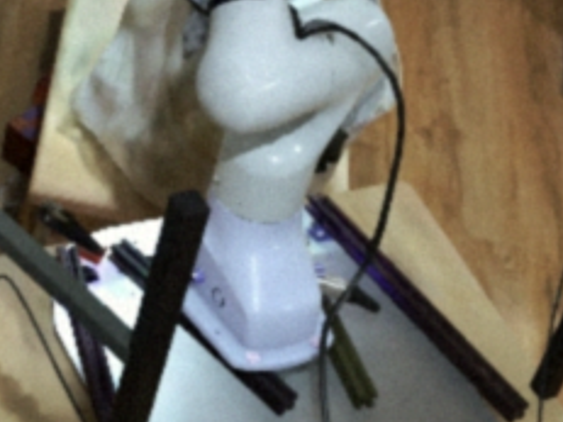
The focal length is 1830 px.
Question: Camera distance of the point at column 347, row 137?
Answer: About 2.60 metres

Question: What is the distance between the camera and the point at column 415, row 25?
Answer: About 4.08 metres

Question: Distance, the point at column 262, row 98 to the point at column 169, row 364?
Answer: About 0.39 metres

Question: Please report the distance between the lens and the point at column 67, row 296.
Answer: About 1.70 metres

